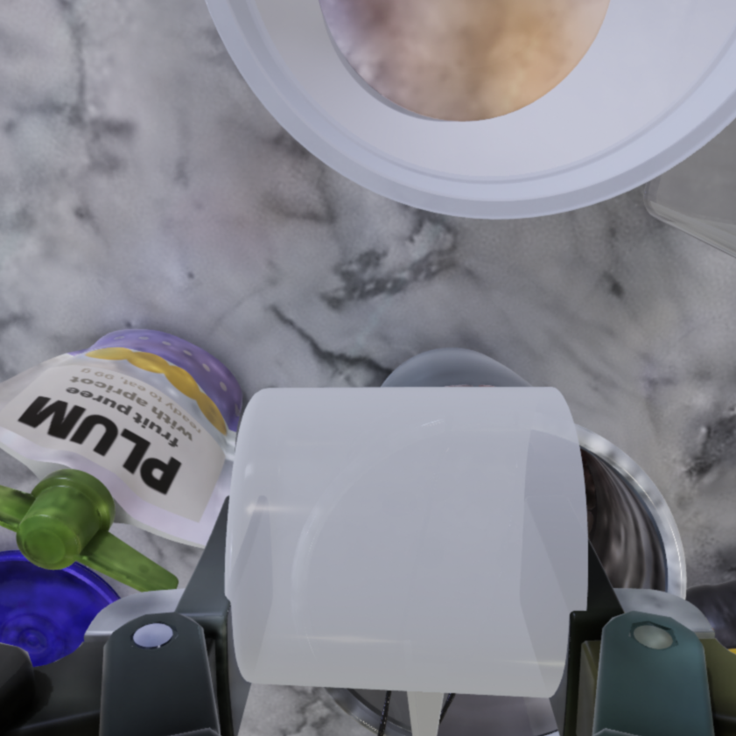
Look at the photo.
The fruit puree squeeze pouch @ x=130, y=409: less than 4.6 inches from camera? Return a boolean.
false
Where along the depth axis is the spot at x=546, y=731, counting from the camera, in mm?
215 millimeters
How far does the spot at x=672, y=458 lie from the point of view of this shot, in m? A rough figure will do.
0.32 meters
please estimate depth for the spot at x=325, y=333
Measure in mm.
308 millimeters
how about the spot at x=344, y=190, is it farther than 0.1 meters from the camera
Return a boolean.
true
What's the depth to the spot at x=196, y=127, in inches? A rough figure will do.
11 inches
